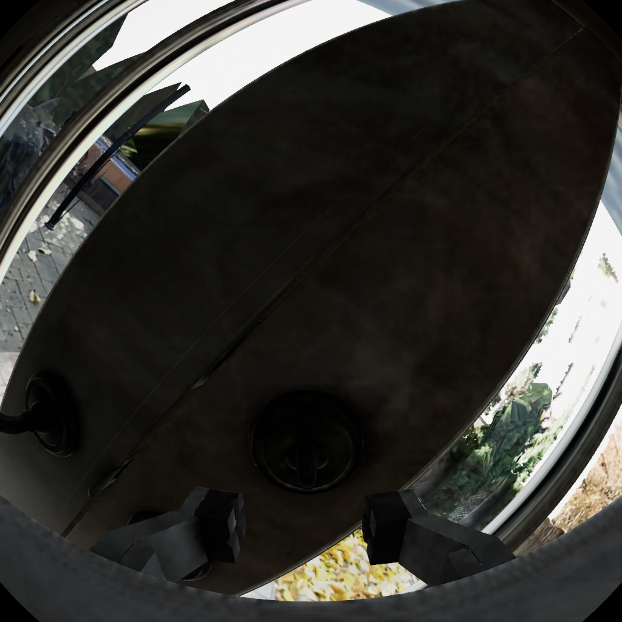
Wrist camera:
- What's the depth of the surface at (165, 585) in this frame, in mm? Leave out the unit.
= 25
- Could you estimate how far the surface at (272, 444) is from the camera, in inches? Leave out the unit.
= 5.0
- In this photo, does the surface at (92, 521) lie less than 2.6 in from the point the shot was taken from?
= nope
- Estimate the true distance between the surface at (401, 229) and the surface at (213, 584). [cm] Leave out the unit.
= 28.1
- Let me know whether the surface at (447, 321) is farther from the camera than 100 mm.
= yep
